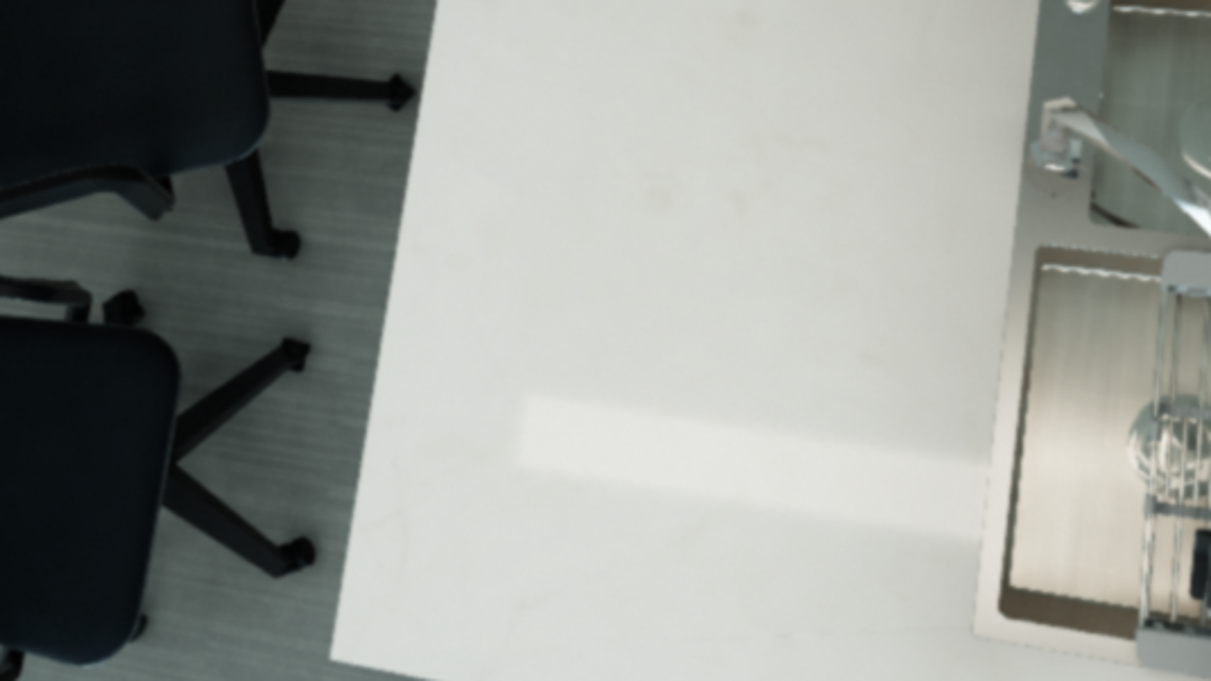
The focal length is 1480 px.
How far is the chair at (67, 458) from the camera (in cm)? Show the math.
True size: about 53.5 cm
Edges: (67, 281), (67, 665)
Size in pixels = 665 - 281 = 384 px
Depth = focal length * true size / size in pixels = 1480 * 53.5 / 384 = 206.2 cm
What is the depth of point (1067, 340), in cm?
172.4
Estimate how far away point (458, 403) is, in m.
1.666
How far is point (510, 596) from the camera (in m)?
1.616
